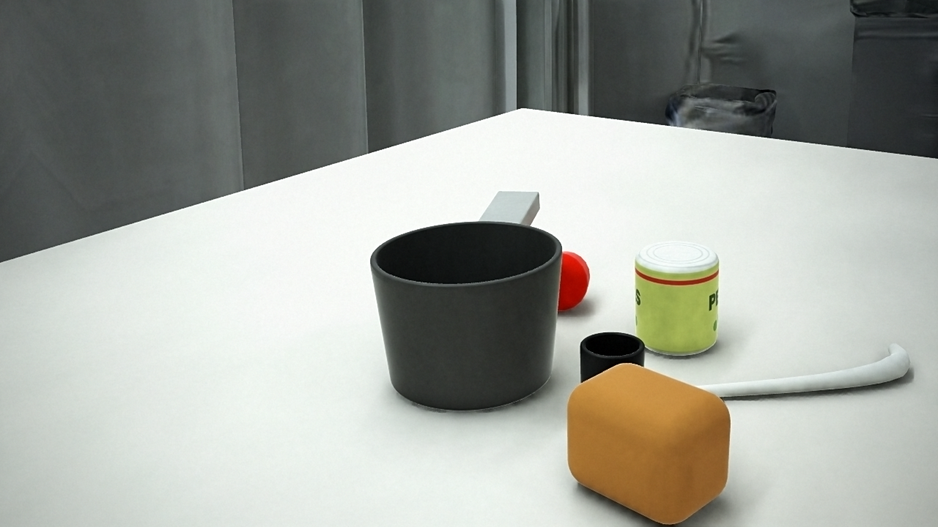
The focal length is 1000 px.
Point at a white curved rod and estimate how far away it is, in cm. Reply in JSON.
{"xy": [835, 380], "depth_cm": 48.3}
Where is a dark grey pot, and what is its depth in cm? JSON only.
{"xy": [445, 318], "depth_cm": 46.1}
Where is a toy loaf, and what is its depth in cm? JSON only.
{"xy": [652, 443], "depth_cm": 37.4}
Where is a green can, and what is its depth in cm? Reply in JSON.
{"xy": [684, 278], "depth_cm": 51.3}
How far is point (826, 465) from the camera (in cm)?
42.7
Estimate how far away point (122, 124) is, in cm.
155.1
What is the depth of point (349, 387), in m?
0.515
